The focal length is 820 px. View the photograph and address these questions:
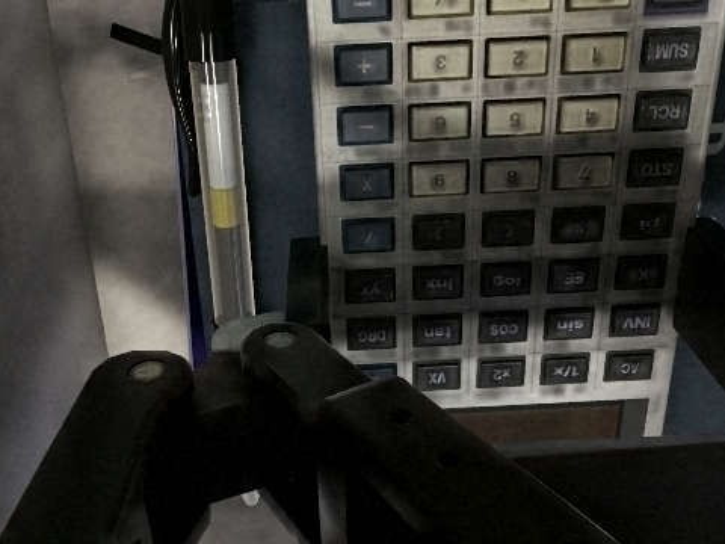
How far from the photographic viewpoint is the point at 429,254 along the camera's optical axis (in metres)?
0.155

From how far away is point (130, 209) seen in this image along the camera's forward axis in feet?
0.706

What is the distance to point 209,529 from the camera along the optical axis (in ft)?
0.753

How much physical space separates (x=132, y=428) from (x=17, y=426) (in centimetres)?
7.8

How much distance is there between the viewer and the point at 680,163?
0.491 feet

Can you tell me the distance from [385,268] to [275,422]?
4.8cm

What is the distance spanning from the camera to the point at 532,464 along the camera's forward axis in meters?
0.095

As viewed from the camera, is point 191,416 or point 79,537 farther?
point 191,416

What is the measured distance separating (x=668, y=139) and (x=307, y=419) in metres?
0.087

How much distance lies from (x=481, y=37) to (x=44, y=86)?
107 millimetres

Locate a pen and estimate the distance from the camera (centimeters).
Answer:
(219,159), 17.2 centimeters

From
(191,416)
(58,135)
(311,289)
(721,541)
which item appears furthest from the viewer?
(58,135)

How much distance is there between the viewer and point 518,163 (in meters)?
0.147

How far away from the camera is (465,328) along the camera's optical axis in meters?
0.162

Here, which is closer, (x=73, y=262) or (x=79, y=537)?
(x=79, y=537)

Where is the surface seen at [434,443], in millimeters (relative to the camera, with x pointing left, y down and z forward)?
(-8, 18, 88)

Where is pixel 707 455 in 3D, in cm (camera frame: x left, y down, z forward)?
(-4.0, 2.1, 9.6)

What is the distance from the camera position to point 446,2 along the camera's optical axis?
0.134 meters
